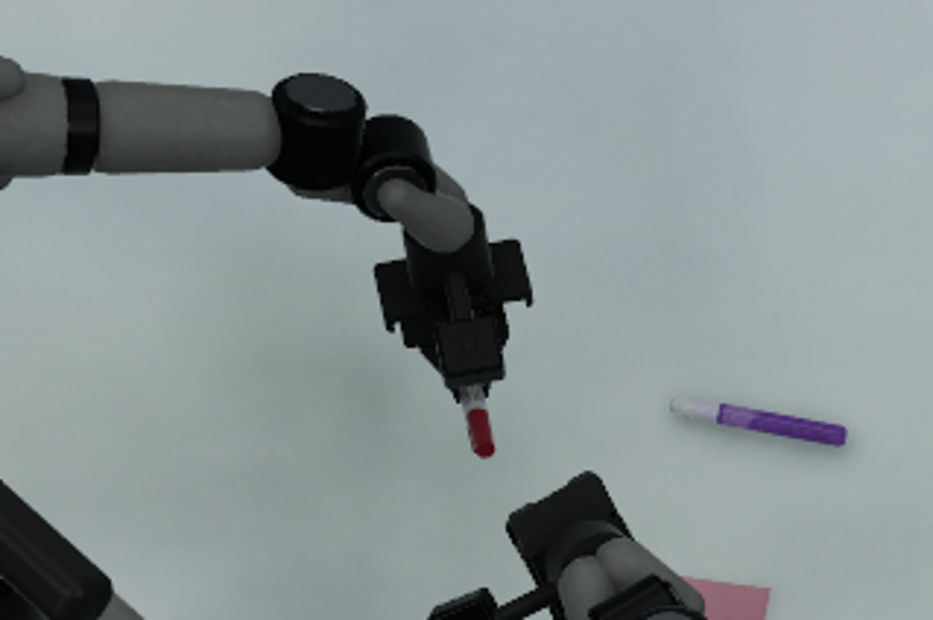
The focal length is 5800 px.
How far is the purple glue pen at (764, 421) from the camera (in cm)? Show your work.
True size: about 9.5 cm
Opposite edges: (716, 413), (847, 437)
Size in the image = sqrt((847 - 716)^2 + (437 - 413)^2) = 133 px
Distance from the camera = focal length * true size / size in the image = 5800 * 9.5 / 133 = 414.3 cm
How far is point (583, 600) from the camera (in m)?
3.655
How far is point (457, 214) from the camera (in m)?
3.890
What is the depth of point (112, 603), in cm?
352.1
